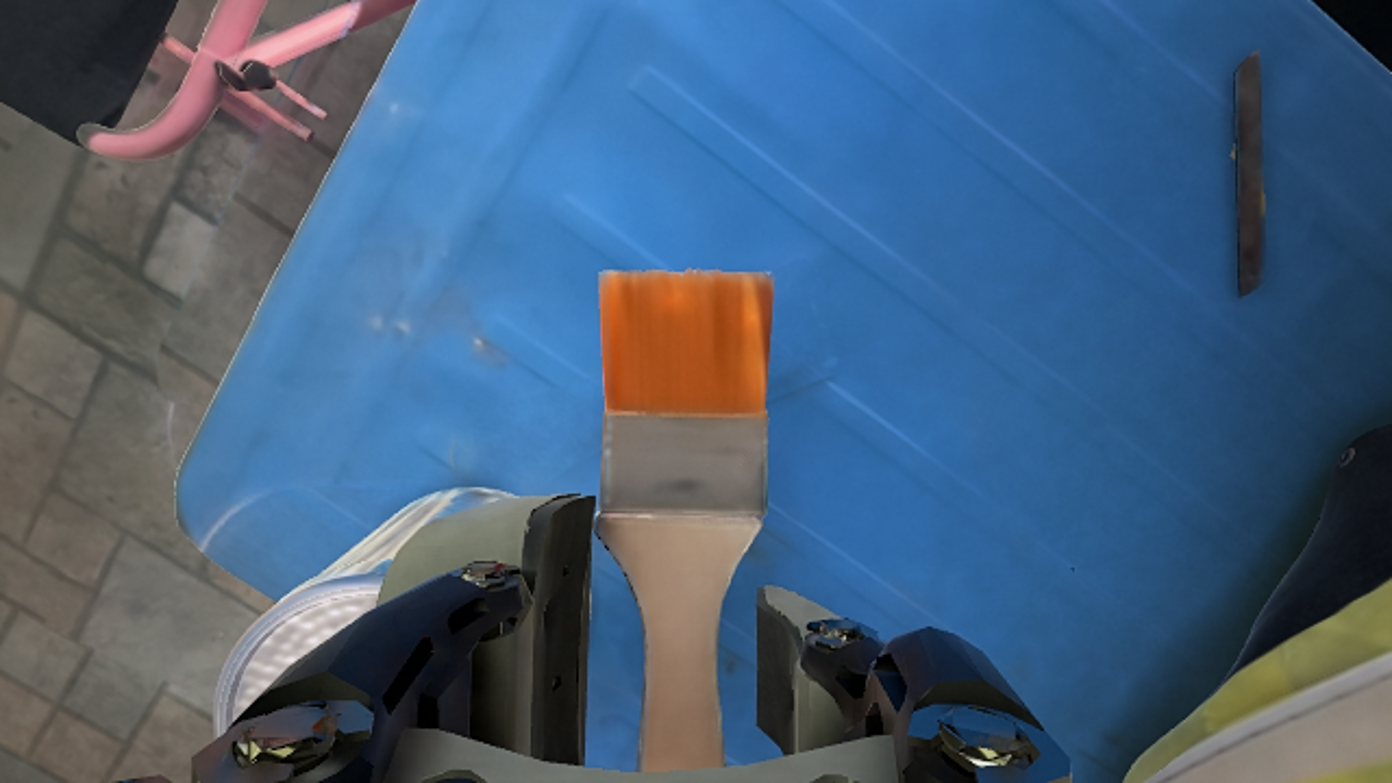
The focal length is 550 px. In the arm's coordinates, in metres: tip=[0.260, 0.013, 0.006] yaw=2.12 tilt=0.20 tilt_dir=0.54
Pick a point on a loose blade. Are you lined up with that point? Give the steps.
Loose blade: at (1245, 70)
Going straight down, the gripper lands at: (686, 481)
Error right in the image: about 0.181 m
Error up in the image: about 0.140 m
Image right, in the arm's axes = (cos(yaw), sin(yaw)) = (cos(2.12), sin(2.12)) = (-0.522, 0.853)
Image up, in the arm's axes = (-sin(yaw), cos(yaw)) = (-0.853, -0.522)
Move = error right * image right + error up * image up = 0.181 * (-0.522, 0.853) + 0.140 * (-0.853, -0.522) = (-0.214, 0.081) m
New position = tip + move = (0.260, 0.013) + (-0.214, 0.081) = (0.046, 0.094) m
Length of the move = sqrt((-0.214)^2 + 0.081^2) = 0.229 m
Lined up (within 0.02 m)? 0.229 >= 0.02, so no
